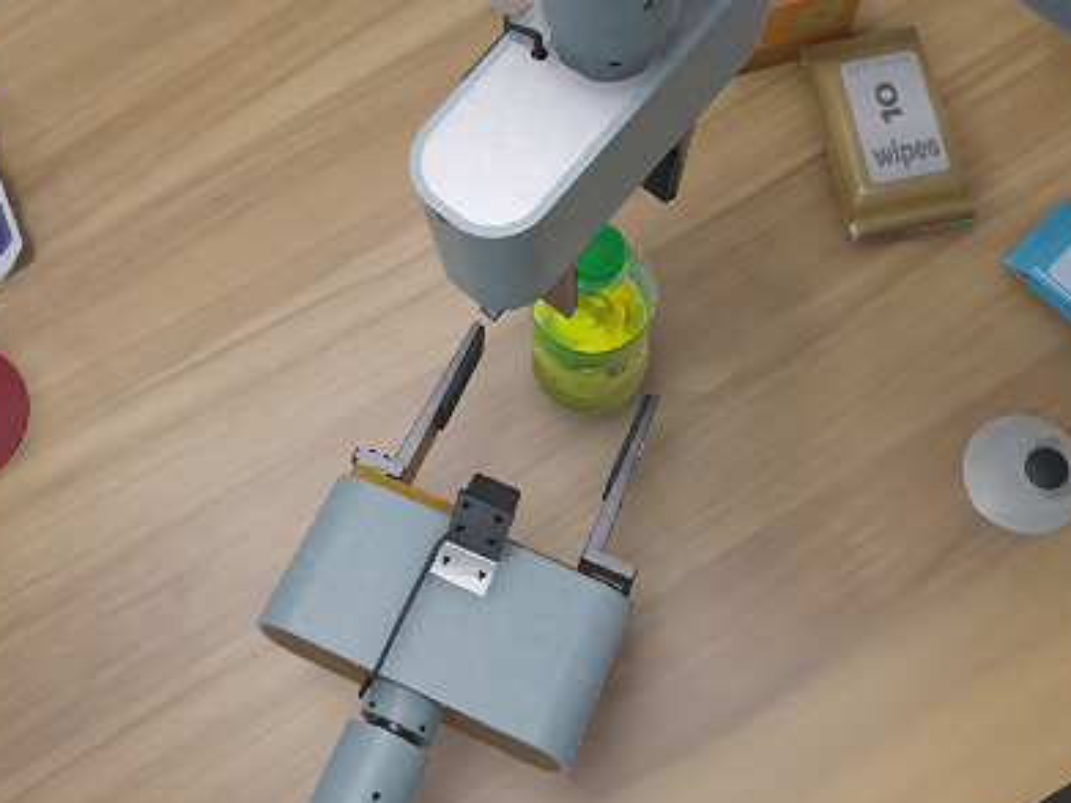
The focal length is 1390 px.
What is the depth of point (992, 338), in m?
0.80
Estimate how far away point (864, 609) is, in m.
0.77
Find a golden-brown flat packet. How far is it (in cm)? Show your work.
Position in the image: (894, 165)
Edges: (827, 150), (944, 117)
Span in pixels = √((944 - 827)² + (150 - 117)²) = 122 px
Real span ≈ 6.8 cm
Depth = focal length · real span / span in pixels = 1390 · 6.8 / 122 = 77.5 cm
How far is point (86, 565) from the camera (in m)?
0.81
